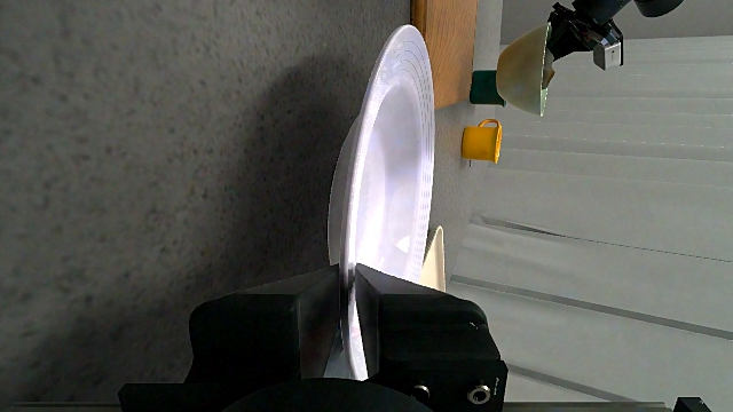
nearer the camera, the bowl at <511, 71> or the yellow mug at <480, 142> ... the bowl
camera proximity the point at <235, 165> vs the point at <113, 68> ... the point at <113, 68>
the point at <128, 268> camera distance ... 15 centimetres
